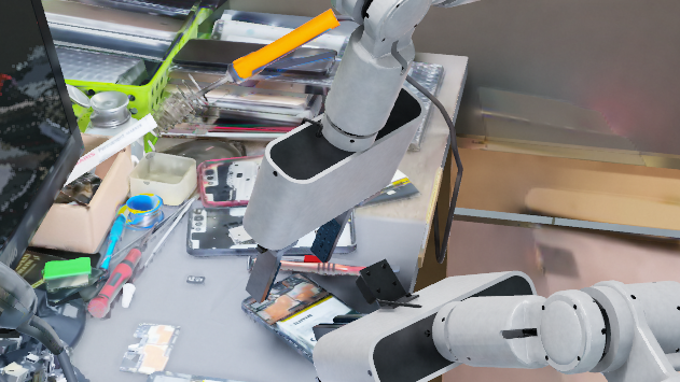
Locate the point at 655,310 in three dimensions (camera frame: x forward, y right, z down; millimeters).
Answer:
(1142, 218, 83)

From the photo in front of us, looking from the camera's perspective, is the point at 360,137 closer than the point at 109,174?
Yes

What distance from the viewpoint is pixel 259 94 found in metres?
1.690

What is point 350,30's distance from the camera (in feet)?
6.049

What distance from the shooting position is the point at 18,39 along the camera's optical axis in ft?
4.715

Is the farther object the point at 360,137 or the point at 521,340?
the point at 360,137

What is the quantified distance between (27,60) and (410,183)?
404mm

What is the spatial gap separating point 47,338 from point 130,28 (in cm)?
67.7

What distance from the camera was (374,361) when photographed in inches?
47.80

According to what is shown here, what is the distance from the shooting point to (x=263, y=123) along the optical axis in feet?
5.576

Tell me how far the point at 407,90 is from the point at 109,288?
0.326 m

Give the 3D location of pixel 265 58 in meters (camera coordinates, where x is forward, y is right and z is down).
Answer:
(1.622, -0.073, -0.130)

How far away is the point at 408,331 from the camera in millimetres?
1232

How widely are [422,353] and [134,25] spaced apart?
0.662 m

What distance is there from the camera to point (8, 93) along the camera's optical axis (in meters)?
1.411

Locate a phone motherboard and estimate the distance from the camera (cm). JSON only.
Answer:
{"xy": [157, 347], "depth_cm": 142.0}

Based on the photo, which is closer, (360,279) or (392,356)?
(392,356)

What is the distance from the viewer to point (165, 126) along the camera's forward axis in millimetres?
1634

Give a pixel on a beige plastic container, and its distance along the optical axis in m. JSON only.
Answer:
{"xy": [148, 175], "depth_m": 1.643}
